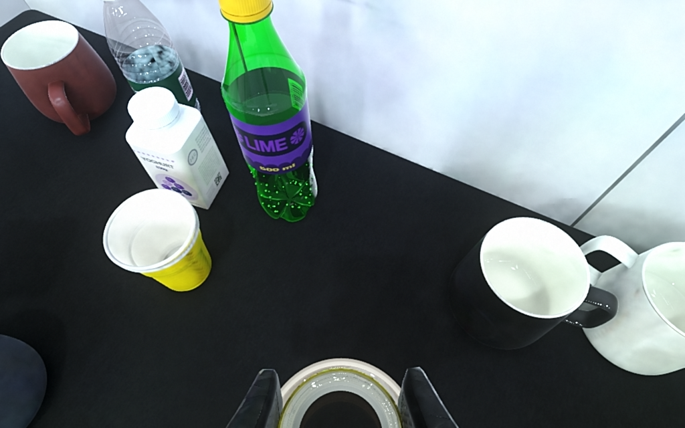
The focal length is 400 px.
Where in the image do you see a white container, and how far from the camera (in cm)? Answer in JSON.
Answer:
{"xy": [182, 163], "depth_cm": 37.0}

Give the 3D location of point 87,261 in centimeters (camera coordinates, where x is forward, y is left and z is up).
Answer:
(40.8, 25.8, -4.8)

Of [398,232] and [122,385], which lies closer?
[122,385]

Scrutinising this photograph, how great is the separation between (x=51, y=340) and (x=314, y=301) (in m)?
0.243

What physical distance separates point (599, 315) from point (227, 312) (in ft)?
1.059

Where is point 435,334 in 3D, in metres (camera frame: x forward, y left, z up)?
(0.372, -0.086, -0.111)

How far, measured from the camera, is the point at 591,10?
0.260 metres

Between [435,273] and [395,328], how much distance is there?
0.069 metres

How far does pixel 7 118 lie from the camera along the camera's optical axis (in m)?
0.504

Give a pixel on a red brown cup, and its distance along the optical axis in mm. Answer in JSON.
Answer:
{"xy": [61, 51], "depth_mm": 494}

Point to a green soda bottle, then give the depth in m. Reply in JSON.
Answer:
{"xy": [269, 85], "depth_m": 0.269}

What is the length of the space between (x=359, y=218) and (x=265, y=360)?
0.170m

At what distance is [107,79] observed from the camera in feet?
1.592

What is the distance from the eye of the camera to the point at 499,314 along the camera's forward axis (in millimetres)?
309

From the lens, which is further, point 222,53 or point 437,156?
point 222,53

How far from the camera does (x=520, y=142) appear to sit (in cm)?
37.4

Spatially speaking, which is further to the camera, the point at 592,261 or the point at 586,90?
the point at 592,261

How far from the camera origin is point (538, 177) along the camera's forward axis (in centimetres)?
39.8

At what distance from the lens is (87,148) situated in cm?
48.0

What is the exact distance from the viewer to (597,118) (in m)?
0.317
